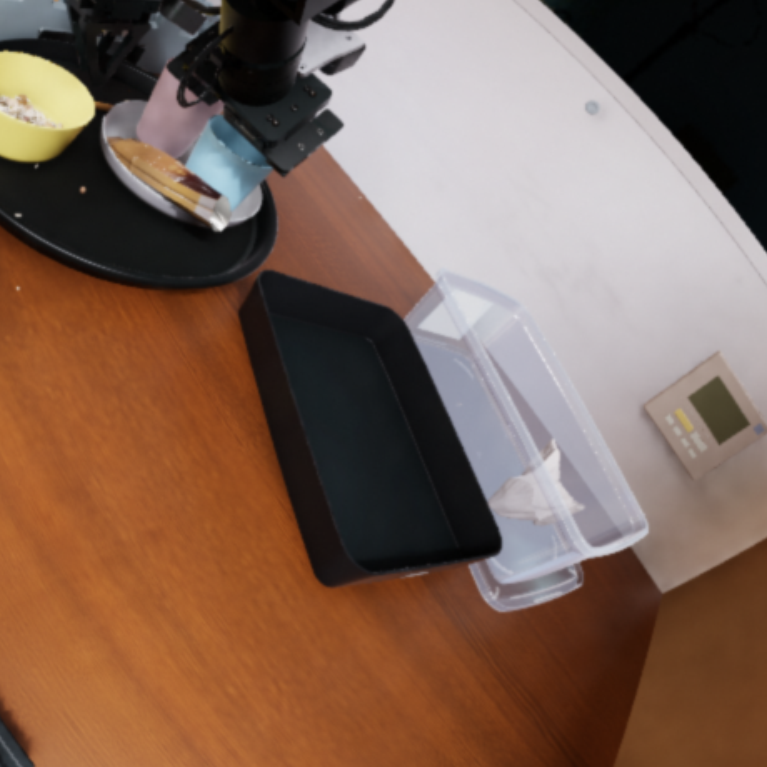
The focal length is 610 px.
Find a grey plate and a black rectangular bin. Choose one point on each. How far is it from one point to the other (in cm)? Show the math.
Grey plate: pixel (115, 124), depth ≈ 53.1 cm
Black rectangular bin: pixel (391, 442), depth ≈ 55.0 cm
Difference across the image ≈ 41.6 cm
Depth difference = 55.0 - 53.1 = 1.9 cm
Straight-line distance = √(difference across the image² + depth difference²) = √(41.6² + 1.9²) = 41.6 cm
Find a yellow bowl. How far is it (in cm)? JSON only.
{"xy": [4, 137], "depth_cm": 38.2}
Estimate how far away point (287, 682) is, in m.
0.337
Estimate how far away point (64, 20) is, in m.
0.504
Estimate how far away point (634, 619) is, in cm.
68.9
